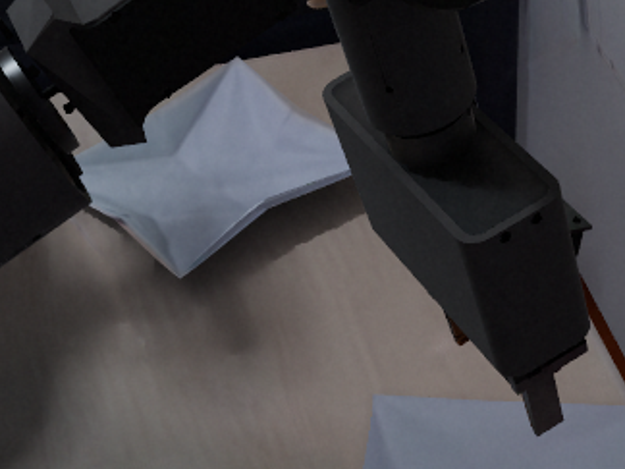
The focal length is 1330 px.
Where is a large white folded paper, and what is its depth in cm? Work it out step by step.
Pixel: (249, 165)
Edges: (120, 219), (300, 108)
Apparent size = sqrt((300 - 120)^2 + (219 - 108)^2) = 211 px
Physical size ≈ 18.3 cm
Distance from the camera = focal length * physical size / apparent size = 1330 * 18.3 / 211 = 115.4 cm
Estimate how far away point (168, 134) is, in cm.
116.1
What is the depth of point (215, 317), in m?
1.022
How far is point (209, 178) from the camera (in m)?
1.133
